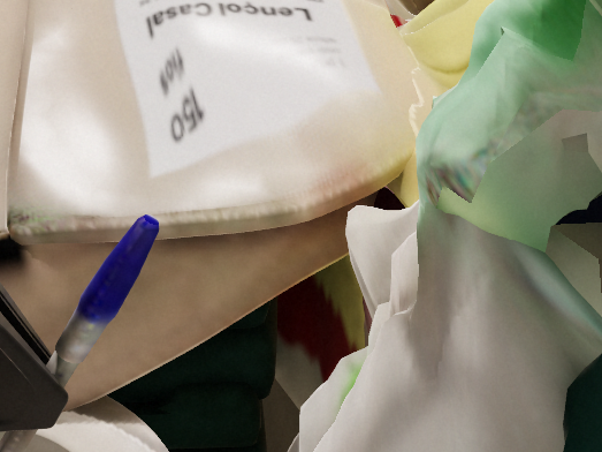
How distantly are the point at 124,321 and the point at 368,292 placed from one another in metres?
0.091

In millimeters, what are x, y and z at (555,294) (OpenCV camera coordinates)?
(53, 14, 180)

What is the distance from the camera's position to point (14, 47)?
1.118ft

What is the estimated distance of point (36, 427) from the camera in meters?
0.233

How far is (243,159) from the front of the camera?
0.316m

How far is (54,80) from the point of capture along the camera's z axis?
32.7cm

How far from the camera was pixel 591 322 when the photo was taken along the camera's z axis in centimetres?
17.8

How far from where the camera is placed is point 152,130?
323 millimetres

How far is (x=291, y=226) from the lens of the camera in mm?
327

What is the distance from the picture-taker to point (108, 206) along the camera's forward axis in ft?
0.984

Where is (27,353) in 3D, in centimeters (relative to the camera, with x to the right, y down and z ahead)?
(-6.7, 3.1, 21.3)

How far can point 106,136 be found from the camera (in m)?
0.320

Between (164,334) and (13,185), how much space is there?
0.245ft

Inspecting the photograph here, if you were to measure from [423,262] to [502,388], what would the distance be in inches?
1.43

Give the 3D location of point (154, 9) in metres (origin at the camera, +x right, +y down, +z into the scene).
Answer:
(-0.058, -0.086, 0.346)
